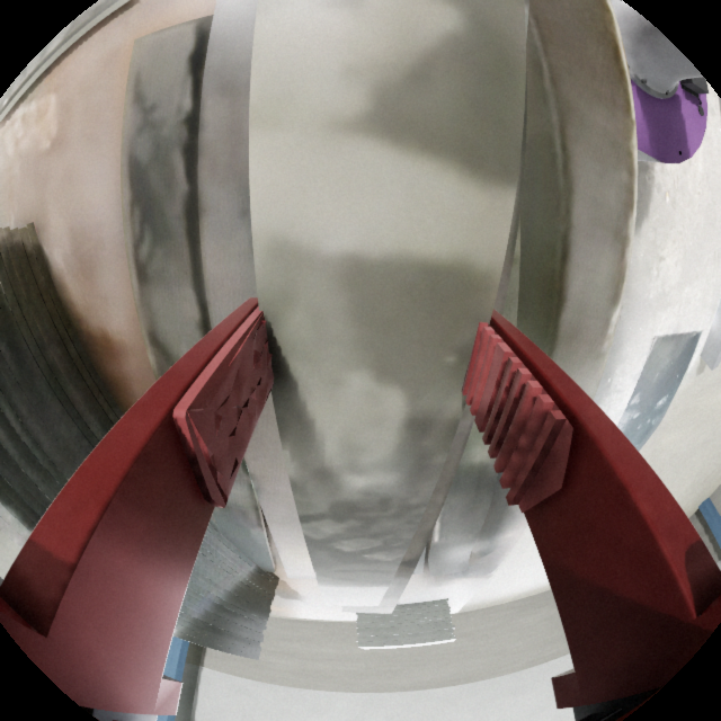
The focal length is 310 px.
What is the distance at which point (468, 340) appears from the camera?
69mm

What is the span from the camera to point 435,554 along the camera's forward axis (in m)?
0.281

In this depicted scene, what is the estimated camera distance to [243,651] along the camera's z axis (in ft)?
0.719

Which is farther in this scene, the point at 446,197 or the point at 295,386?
the point at 295,386

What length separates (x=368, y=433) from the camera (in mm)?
86

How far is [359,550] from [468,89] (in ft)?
0.590

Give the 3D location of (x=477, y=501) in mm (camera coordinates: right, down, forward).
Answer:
(96, 116, 221)

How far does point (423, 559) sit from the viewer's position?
280 mm

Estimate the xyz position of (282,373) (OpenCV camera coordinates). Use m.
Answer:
(-0.019, 0.003, 0.075)

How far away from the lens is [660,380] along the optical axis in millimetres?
1002

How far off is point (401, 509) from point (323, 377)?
7.1 centimetres

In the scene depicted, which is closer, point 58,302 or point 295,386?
point 295,386

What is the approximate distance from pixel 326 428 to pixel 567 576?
7.0 cm

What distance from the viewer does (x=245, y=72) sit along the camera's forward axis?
0.076 m

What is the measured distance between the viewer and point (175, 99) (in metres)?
0.081

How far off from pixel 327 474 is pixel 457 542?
0.815ft

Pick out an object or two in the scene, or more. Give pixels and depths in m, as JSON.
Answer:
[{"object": "long grey strip", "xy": [356, 269], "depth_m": 0.060}, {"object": "dark rectangular mat", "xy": [661, 372], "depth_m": 0.976}]
